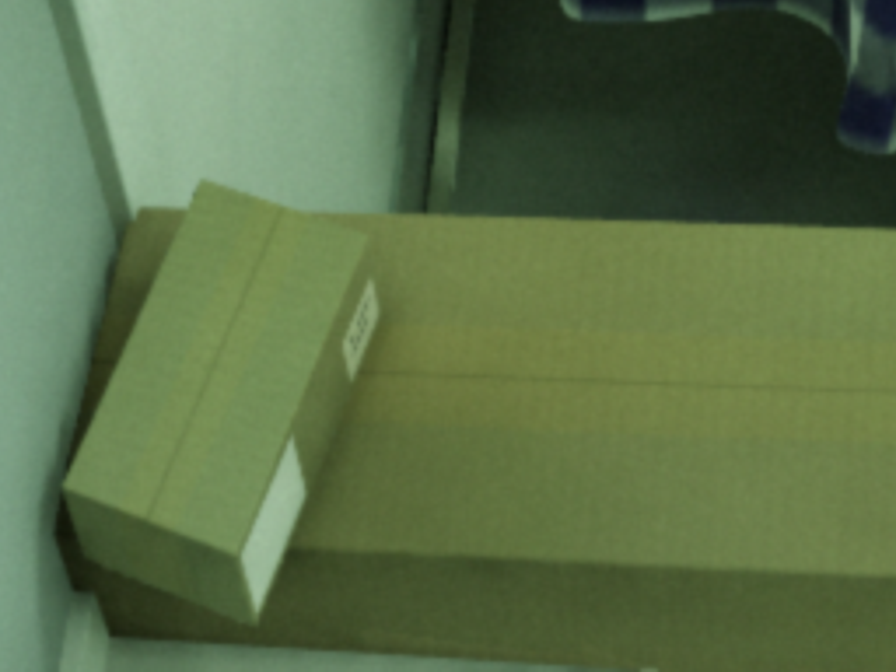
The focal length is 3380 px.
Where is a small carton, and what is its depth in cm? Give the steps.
Pixel: (264, 302)
Endpoints: (147, 583), (300, 210)
Apparent span = sqrt((300 - 147)^2 + (583 - 210)^2) = 403 px
Real span ≈ 15.9 cm
Depth = focal length * real span / apparent span = 3380 * 15.9 / 403 = 133.4 cm
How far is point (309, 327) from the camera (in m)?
1.286
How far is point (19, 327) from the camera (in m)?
1.256
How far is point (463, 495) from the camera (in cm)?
128.3
